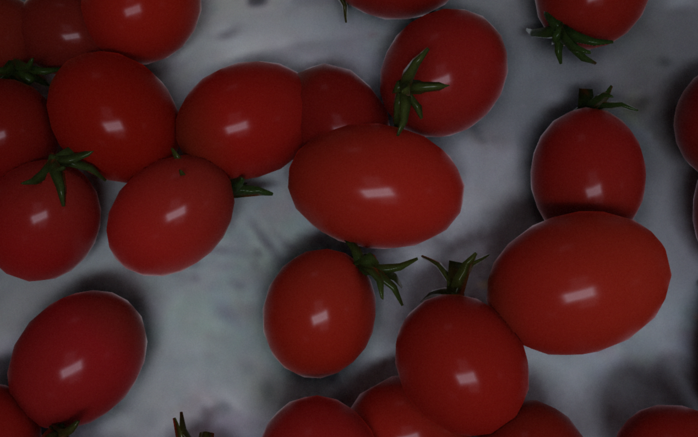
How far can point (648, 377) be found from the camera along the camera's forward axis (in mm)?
192

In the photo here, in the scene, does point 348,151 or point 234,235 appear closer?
point 348,151

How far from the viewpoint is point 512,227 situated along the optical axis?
0.659ft

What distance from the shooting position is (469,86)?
18.4 centimetres

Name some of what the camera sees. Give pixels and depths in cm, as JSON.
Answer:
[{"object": "cherry tomato", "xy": [67, 377], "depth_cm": 17.3}]

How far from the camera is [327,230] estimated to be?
18.4 centimetres

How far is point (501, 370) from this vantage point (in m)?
0.162

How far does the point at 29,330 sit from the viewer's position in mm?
178

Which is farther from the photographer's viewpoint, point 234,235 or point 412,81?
point 234,235

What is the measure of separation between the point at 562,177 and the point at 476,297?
34 mm

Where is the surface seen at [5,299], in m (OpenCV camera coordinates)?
(-0.079, 0.019, 0.201)

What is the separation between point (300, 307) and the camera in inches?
6.86

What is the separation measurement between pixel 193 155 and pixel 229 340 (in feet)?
0.139

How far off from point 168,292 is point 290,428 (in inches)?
2.10

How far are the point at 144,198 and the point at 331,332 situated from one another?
0.047m

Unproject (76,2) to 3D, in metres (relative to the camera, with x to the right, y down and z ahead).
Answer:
(-0.061, -0.049, 0.197)

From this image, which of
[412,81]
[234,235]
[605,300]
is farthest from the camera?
[234,235]

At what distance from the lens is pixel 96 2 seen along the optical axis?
19.1 cm
